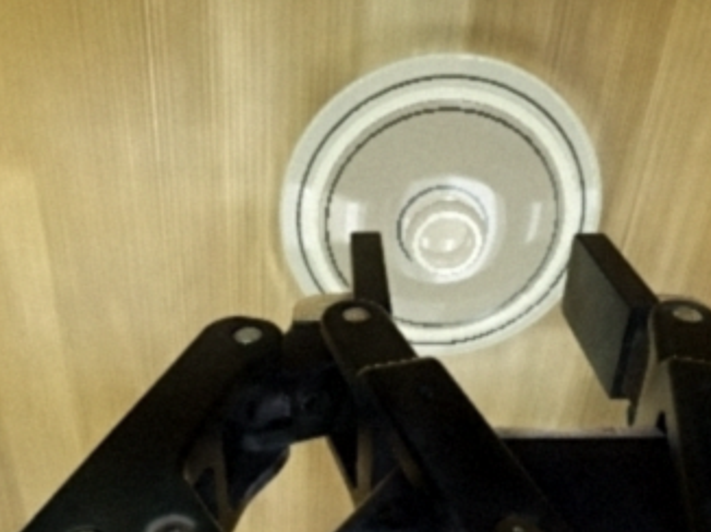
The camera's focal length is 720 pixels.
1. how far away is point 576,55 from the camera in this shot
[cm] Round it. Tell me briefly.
The distance between the lens and point 576,55 is 20 cm.
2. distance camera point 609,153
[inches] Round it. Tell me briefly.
Looking through the camera, point 609,153 is about 8 in away.
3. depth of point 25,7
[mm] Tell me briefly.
Along the camera's viewing axis, point 25,7 is 188 mm out.
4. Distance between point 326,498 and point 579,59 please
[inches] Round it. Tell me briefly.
Straight-line distance, point 326,498 to point 579,59: 7 in.
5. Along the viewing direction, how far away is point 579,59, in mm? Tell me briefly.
From where the picture was taken, point 579,59 is about 197 mm away.
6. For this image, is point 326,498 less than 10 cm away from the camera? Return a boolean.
false
